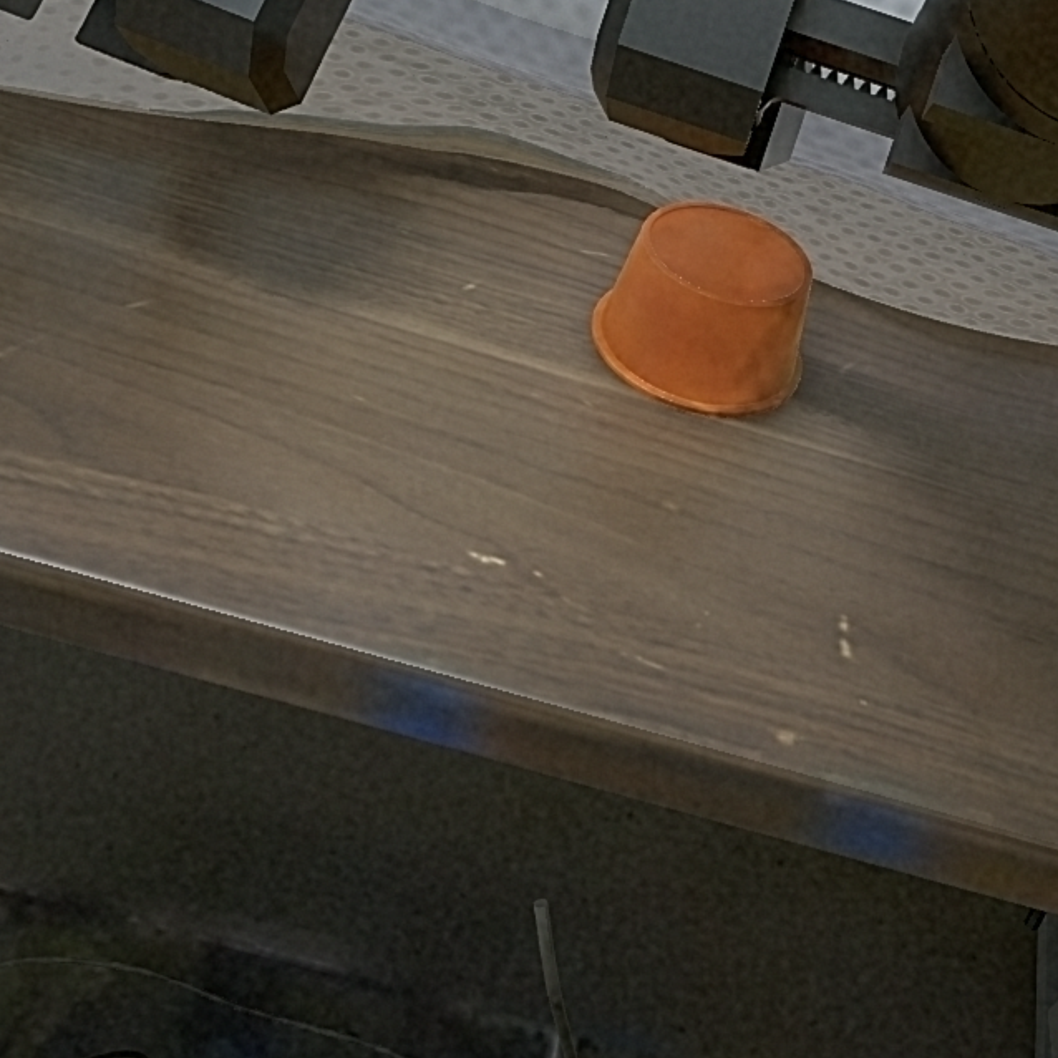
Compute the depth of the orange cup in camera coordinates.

333 mm

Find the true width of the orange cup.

54 mm

